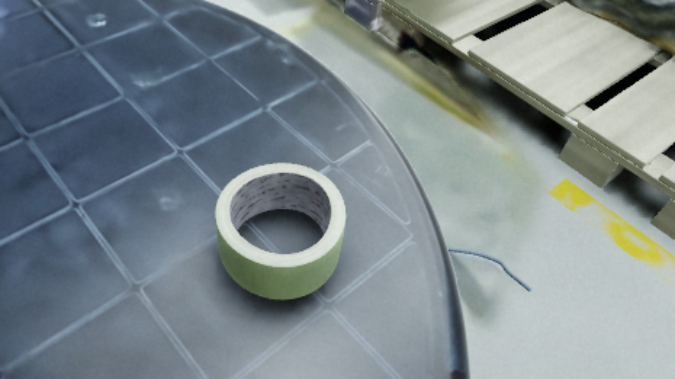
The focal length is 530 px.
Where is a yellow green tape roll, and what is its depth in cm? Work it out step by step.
Location: (292, 180)
Opposite edges: (280, 164), (280, 299)
Span in the image = 299 - 164 = 135 px
Real span: about 10.5 cm
Distance = focal length * real span / span in the image = 530 * 10.5 / 135 = 41.2 cm
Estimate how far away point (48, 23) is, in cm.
62.6
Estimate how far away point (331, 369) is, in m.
0.367
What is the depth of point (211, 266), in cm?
41.7
